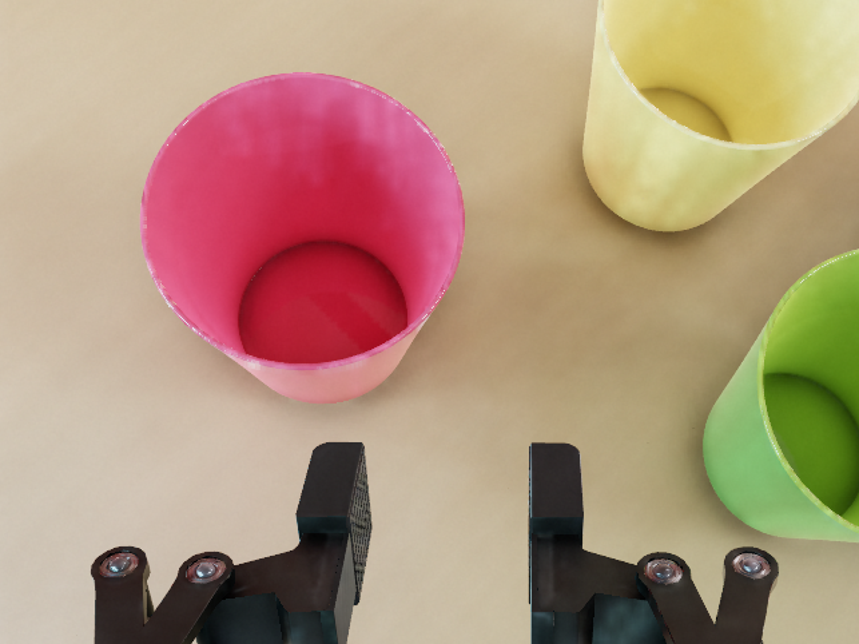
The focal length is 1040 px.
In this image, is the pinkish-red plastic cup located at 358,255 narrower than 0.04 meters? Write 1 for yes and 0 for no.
0
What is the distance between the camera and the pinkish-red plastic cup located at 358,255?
0.326 meters
